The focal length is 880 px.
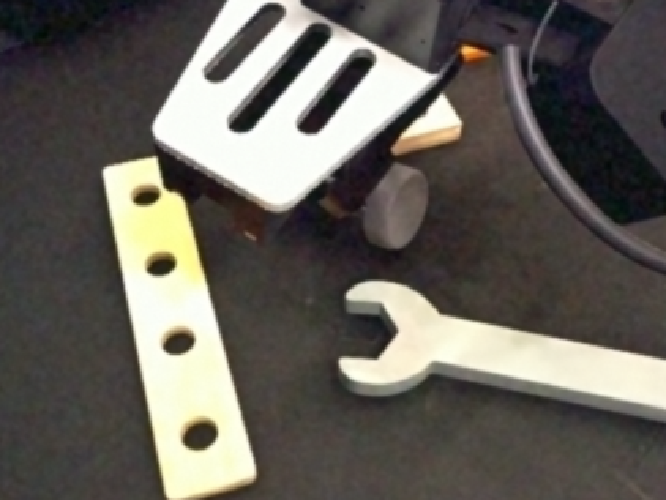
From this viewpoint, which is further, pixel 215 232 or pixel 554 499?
pixel 215 232

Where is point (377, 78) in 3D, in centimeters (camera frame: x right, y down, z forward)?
(1.2, -4.7, 23.7)

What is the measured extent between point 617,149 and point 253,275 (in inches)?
6.83

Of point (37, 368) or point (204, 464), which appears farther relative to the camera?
point (37, 368)

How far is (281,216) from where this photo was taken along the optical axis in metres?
0.239

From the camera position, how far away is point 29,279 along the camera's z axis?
1.119 ft

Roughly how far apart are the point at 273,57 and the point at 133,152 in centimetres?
16.2

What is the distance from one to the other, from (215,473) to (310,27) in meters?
0.144

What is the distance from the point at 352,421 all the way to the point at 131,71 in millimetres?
210

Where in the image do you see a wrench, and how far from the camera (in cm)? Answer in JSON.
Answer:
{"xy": [434, 349], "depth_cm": 31.0}

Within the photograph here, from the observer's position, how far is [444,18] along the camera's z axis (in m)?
0.219

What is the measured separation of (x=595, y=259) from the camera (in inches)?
13.68

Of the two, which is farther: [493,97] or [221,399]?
[493,97]

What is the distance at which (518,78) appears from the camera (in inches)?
7.96

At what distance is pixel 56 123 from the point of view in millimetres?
395

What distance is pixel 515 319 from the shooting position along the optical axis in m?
0.330

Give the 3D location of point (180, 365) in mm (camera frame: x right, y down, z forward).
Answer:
(-53, 40, 311)

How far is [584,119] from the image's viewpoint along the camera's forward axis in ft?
0.665
